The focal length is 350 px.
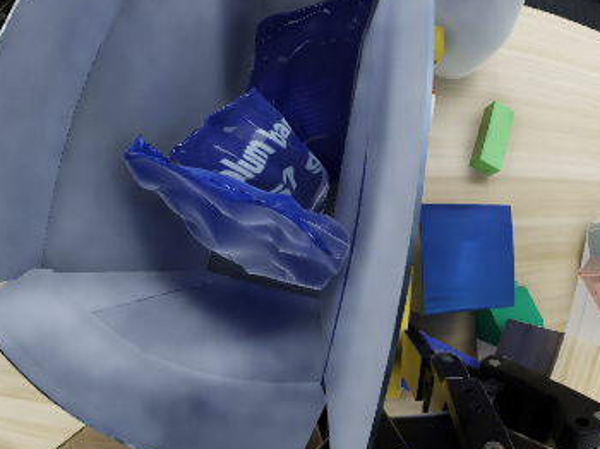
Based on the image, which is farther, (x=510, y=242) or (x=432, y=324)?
(x=432, y=324)

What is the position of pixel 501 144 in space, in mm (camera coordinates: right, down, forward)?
(124, -53, 189)

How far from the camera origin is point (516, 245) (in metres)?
0.20

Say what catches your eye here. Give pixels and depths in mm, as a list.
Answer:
- packet [204,208]: 99 mm

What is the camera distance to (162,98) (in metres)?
0.11

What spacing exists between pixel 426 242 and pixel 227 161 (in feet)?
0.30

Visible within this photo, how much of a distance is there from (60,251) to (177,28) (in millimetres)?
82

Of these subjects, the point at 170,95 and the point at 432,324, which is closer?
the point at 170,95

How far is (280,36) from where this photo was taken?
0.17 meters

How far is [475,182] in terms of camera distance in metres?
0.20

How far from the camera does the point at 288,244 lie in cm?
8.3

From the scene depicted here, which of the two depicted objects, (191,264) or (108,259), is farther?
(191,264)

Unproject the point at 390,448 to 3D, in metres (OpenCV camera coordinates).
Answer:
(0.019, 0.049, 0.063)

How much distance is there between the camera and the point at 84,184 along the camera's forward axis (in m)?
0.07

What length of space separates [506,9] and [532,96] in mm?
102

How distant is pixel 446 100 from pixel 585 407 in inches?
7.76

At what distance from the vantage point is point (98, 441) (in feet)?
0.42

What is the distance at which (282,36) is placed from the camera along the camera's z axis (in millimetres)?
166
